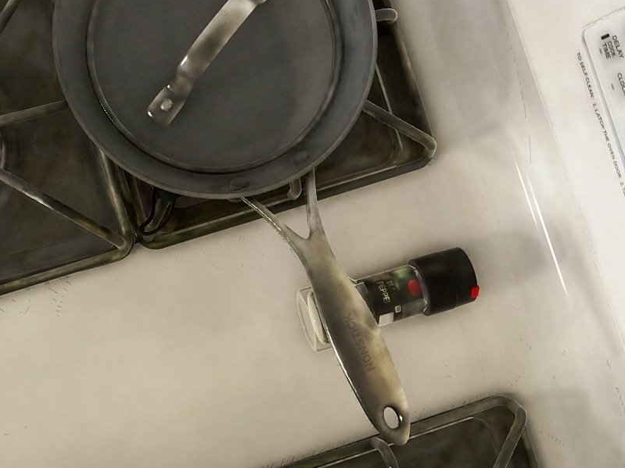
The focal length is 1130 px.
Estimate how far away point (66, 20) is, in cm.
71.3
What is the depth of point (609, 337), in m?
0.766
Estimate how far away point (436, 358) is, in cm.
79.3
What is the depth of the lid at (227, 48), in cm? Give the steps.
Physical size ≈ 16.8 cm
Endpoints: (85, 48), (341, 48)
Size in pixels = 341 − 85 = 256 px
Depth = focal length × physical size / size in pixels = 1130 × 16.8 / 256 = 74.2 cm
